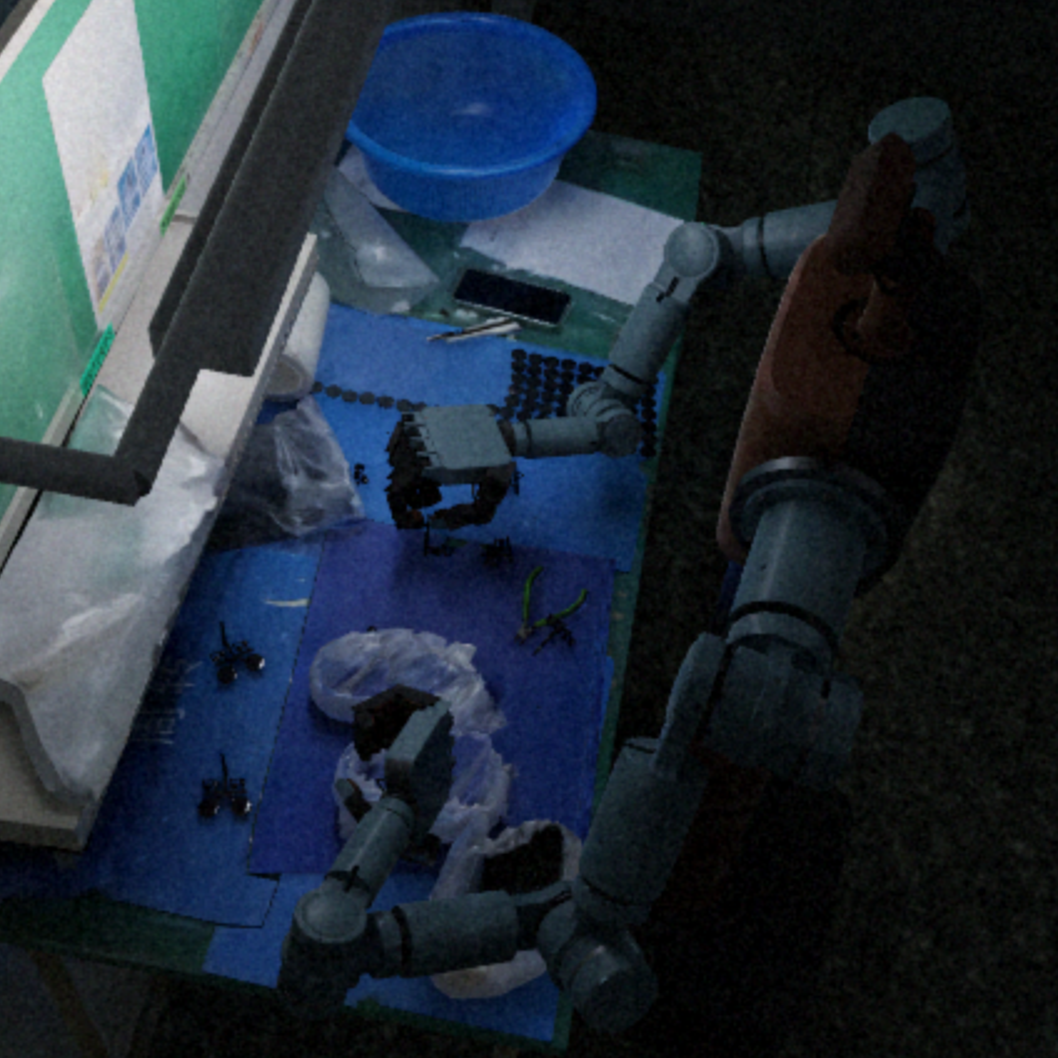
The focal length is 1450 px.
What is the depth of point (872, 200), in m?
1.246
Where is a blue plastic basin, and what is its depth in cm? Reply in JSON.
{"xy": [435, 133], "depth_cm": 233.9}
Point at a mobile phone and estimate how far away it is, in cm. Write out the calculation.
Pixel: (482, 288)
Edge pixels: (457, 286), (566, 313)
Span in pixels = √((566 - 457)² + (313 - 286)²) = 112 px
Physical span ≈ 16.6 cm
Depth = focal length · physical span / span in pixels = 1450 · 16.6 / 112 = 214.9 cm
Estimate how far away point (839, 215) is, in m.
1.263
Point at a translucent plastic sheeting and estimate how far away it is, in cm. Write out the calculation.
Pixel: (73, 585)
Edge pixels: (5, 564), (166, 629)
Span in pixels = √((166 - 5)² + (629 - 564)²) = 174 px
Physical span ≈ 15.4 cm
Depth = focal length · physical span / span in pixels = 1450 · 15.4 / 174 = 128.3 cm
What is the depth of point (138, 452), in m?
0.866
